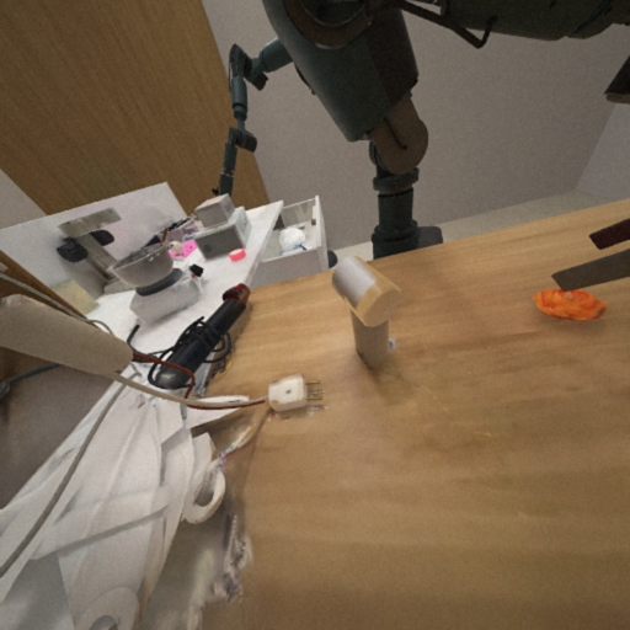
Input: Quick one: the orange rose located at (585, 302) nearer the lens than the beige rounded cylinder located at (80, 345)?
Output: Nope.
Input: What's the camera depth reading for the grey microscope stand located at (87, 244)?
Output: ~648 mm.
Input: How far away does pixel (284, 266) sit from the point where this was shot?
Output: ~655 mm.
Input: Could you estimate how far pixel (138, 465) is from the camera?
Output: ~184 mm.
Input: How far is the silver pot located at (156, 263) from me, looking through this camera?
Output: ~431 mm.
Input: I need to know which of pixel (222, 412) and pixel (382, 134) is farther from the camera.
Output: Pixel (382, 134).
